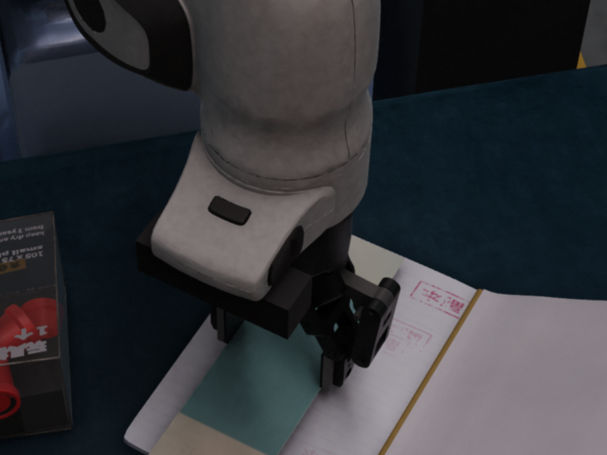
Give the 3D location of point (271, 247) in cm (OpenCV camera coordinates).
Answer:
(-1.6, 1.0, 80.4)

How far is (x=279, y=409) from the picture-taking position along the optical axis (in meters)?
0.975

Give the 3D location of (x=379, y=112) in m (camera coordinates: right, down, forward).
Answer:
(0.054, -0.082, 1.160)

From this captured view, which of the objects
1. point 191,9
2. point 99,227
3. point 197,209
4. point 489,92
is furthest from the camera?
point 489,92

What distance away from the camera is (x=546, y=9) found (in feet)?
4.338

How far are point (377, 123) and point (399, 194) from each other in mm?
68

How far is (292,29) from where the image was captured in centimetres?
73.1

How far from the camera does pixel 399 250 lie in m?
1.080

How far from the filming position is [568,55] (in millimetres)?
1369

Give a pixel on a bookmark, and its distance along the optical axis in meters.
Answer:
[255, 391], 0.983 meters

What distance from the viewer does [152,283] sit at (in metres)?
1.059

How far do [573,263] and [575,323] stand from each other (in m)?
0.095

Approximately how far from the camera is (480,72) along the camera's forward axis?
1.365 m

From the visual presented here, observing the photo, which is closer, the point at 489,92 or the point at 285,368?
the point at 285,368

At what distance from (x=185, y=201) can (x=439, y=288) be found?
0.277 metres

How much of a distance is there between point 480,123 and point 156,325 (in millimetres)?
283

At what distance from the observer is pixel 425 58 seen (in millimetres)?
1341

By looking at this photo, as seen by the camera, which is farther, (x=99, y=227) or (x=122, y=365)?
(x=99, y=227)
